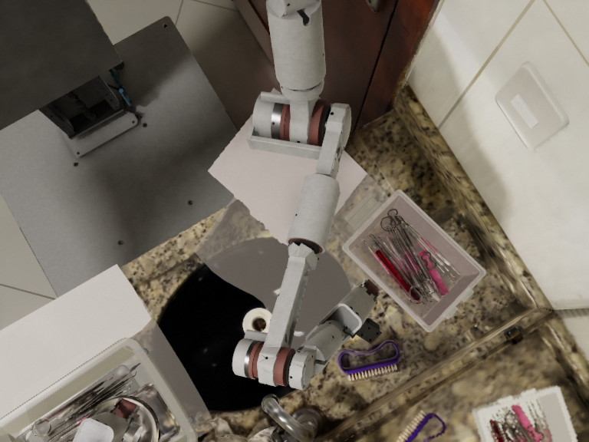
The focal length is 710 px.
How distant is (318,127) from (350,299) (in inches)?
9.48

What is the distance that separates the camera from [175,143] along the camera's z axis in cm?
168.6

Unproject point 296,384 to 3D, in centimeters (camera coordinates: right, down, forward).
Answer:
(0.2, 19.4, 84.2)

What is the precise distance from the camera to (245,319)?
4.283 feet

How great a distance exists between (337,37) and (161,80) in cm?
53.4

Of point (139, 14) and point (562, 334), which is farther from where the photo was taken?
point (139, 14)

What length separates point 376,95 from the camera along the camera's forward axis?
1.296m

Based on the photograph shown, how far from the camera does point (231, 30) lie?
2147 mm

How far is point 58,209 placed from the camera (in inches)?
65.38

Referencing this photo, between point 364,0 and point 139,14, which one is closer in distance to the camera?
point 364,0

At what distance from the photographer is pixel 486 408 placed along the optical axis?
784mm

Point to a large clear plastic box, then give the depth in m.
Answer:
(93, 374), 1.046 m

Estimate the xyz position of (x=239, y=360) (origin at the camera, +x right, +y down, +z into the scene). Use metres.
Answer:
(-0.067, 0.170, 0.862)

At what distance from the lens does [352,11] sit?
117.2cm

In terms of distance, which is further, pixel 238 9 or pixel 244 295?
pixel 238 9

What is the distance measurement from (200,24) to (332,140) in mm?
1321

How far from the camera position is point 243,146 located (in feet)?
3.985

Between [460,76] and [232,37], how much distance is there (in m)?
1.317
